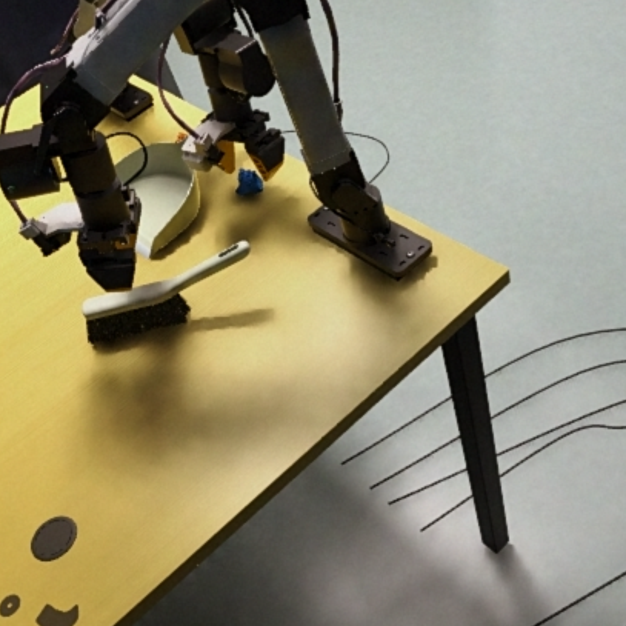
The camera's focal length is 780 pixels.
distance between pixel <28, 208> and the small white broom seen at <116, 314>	44 cm
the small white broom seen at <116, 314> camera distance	110 cm
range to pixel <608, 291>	190 cm
